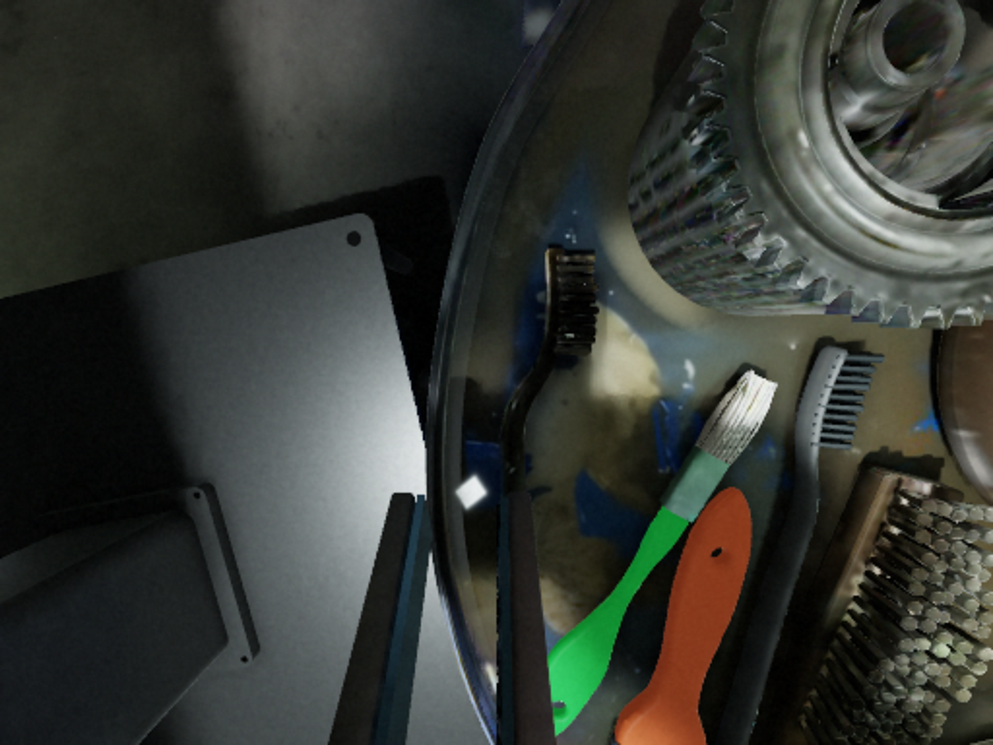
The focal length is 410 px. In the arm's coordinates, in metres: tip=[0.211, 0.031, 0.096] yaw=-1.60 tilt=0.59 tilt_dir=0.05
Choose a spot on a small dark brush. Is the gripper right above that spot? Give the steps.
Small dark brush: pixel (584, 284)
Going straight down, the gripper lands at: (479, 458)
Offset right in the picture ≈ 0.039 m
Offset up in the picture ≈ 0.067 m
Picture right, in the arm's axes = (cos(yaw), sin(yaw)) = (cos(-1.60), sin(-1.60)) = (-0.029, -1.000)
Picture up, in the arm's axes = (-sin(yaw), cos(yaw)) = (1.000, -0.029)
Move = offset right × picture right + offset up × picture up = 0.039 × (-0.029, -1.000) + 0.067 × (1.000, -0.029) = (0.066, -0.041) m
Goal = tip + move = (0.211, 0.031) + (0.066, -0.041) = (0.277, -0.010) m
Distance to move = √(0.066² + (-0.041)²) = 0.078 m
Lined up (within 0.02 m)? 0.078 ≥ 0.02, so no
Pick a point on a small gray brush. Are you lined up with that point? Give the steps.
Small gray brush: pixel (823, 429)
Going straight down, the gripper lands at: (479, 458)
Offset right in the picture ≈ 0.128 m
Offset up in the picture ≈ 0.015 m
Picture right, in the arm's axes = (cos(yaw), sin(yaw)) = (cos(-1.60), sin(-1.60)) = (-0.029, -1.000)
Picture up, in the arm's axes = (-sin(yaw), cos(yaw)) = (1.000, -0.029)
Move = offset right × picture right + offset up × picture up = 0.128 × (-0.029, -1.000) + 0.015 × (1.000, -0.029) = (0.011, -0.128) m
Goal = tip + move = (0.211, 0.031) + (0.011, -0.128) = (0.222, -0.097) m
Distance to move = √(0.011² + (-0.128)²) = 0.128 m
Lined up (within 0.02 m)? 0.128 ≥ 0.02, so no
